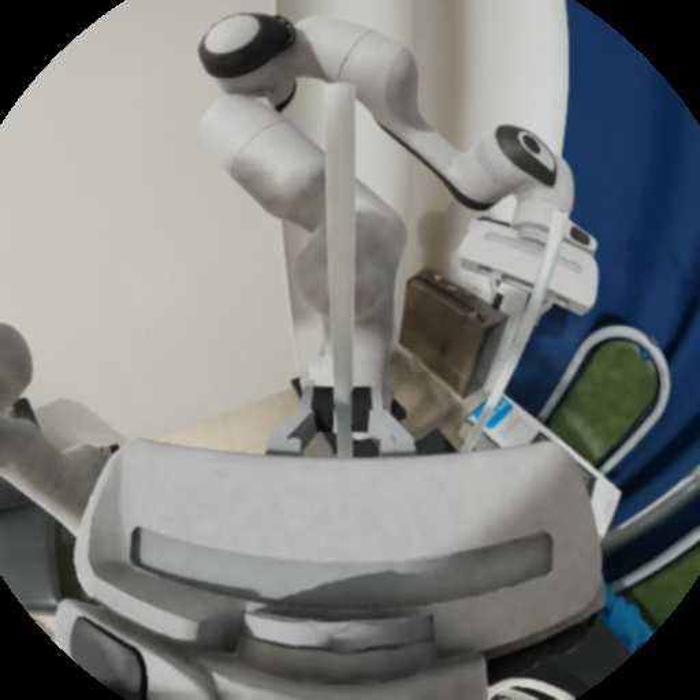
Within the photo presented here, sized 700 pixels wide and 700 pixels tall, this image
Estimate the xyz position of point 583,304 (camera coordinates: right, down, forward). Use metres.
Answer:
(0.289, -0.057, 0.270)

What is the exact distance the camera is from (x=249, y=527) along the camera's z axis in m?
0.07

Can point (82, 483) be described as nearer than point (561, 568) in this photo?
No

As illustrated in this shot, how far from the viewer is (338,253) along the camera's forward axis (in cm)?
9.3

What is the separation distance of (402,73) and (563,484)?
0.43 metres

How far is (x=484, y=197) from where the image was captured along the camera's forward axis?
367mm

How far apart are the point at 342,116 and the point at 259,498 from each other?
0.12 m

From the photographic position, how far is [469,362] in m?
1.02

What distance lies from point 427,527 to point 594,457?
929 mm

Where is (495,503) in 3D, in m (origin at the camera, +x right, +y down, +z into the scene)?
(0.049, 0.052, 0.079)

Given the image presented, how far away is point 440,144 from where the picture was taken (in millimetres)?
360

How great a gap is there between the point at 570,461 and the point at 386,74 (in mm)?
416

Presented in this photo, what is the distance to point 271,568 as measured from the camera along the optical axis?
0.07 metres

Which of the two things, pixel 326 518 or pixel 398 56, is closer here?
pixel 326 518

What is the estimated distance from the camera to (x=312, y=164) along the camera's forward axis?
28.1 cm

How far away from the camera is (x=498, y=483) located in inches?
3.34

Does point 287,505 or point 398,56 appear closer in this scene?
point 287,505

